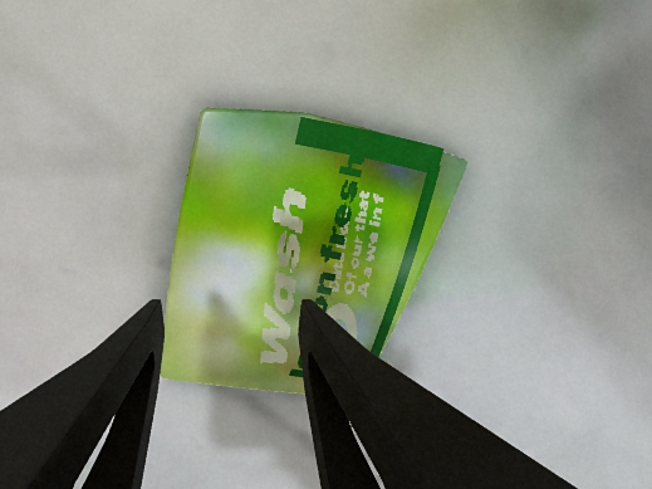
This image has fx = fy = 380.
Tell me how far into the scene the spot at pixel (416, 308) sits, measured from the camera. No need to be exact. 21 cm
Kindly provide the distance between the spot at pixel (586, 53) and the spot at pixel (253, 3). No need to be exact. 14 cm
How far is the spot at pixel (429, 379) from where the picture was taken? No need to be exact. 23 cm
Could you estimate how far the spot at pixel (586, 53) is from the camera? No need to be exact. 18 cm
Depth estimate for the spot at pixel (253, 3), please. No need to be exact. 14 cm
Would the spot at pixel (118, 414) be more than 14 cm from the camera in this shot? nope
